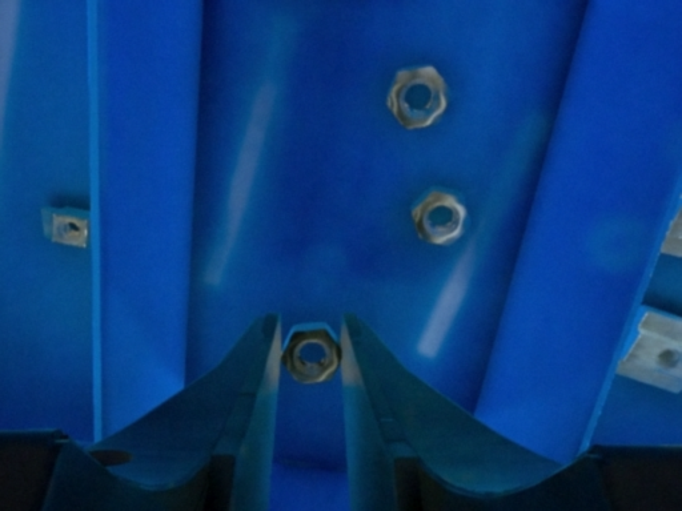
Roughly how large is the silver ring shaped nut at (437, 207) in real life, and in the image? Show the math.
Real size ≈ 1.5 cm
Opposite edges: (431, 185), (449, 244)
Apparent size = sqrt((449 - 431)^2 + (244 - 185)^2) = 62 px
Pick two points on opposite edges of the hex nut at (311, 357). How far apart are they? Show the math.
Real size ≈ 1.4 cm
Opposite edges: (311, 322), (311, 382)
Apparent size = 382 - 322 = 60 px
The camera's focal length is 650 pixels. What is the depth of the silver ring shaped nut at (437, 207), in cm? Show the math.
Depth = focal length * real size / apparent size = 650 * 1.5 / 62 = 15.7 cm
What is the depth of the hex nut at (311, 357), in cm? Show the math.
Depth = focal length * real size / apparent size = 650 * 1.4 / 60 = 15.2 cm
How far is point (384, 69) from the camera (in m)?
0.14
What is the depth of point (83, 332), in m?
0.17
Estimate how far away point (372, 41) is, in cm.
14.1
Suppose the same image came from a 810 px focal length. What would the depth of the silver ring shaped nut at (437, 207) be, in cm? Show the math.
Depth = focal length * real size / apparent size = 810 * 1.5 / 62 = 19.6 cm
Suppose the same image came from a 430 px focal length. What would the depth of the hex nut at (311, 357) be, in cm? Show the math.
Depth = focal length * real size / apparent size = 430 * 1.4 / 60 = 10.0 cm
